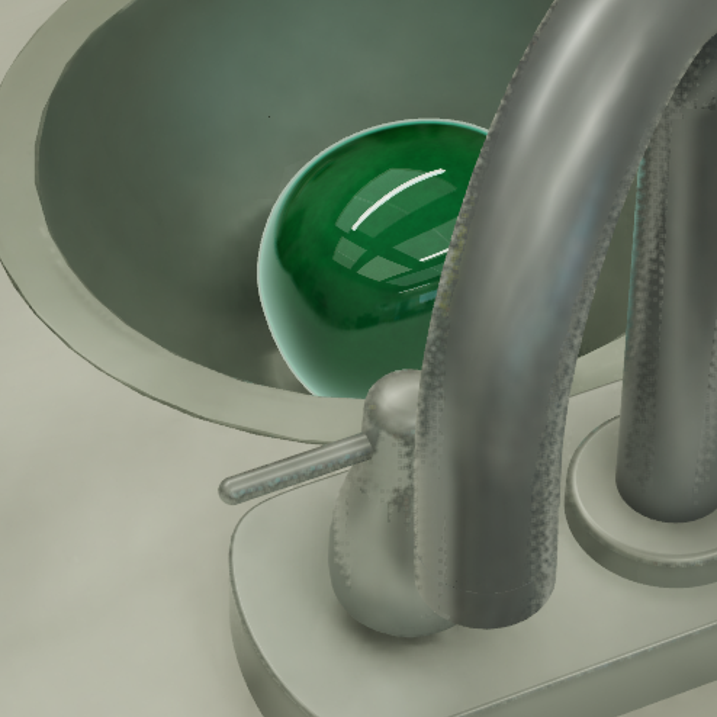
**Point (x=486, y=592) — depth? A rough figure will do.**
39 centimeters.

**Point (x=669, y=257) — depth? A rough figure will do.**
45 centimeters.

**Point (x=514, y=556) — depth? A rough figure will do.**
39 centimeters.

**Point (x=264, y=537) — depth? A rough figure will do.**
51 centimeters.

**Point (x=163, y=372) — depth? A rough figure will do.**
55 centimeters.

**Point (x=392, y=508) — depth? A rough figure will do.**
47 centimeters.

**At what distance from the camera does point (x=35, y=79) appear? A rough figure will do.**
61 centimeters.

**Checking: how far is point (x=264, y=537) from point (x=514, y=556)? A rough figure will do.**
12 centimeters.

